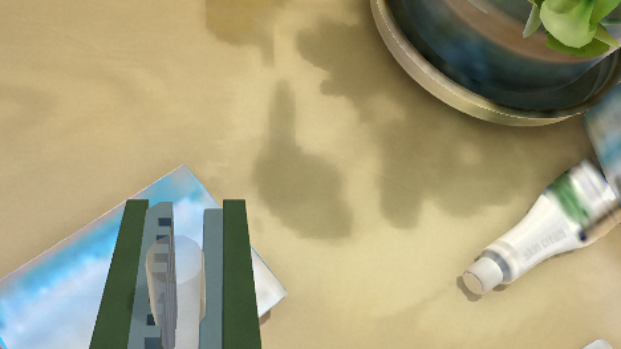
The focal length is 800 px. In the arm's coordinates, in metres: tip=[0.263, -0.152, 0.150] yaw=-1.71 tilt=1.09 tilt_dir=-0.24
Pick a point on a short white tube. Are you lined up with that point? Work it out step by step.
Short white tube: at (568, 219)
Where the gripper would land, going straight down: below the image
Error right in the image ≈ 0.222 m
Error up in the image ≈ 0.110 m
Image right, in the arm's axes = (cos(yaw), sin(yaw)) = (cos(-1.71), sin(-1.71)) = (-0.139, -0.990)
Image up, in the arm's axes = (-sin(yaw), cos(yaw)) = (0.990, -0.139)
Move = error right · image right + error up · image up = 0.222 · (-0.139, -0.990) + 0.110 · (0.990, -0.139) = (0.078, -0.235) m
Goal = tip + move = (0.263, -0.152) + (0.078, -0.235) = (0.341, -0.387) m
Length of the move = √(0.078² + (-0.235)²) = 0.248 m
Lined up (within 0.02 m)? 0.248 ≥ 0.02, so no
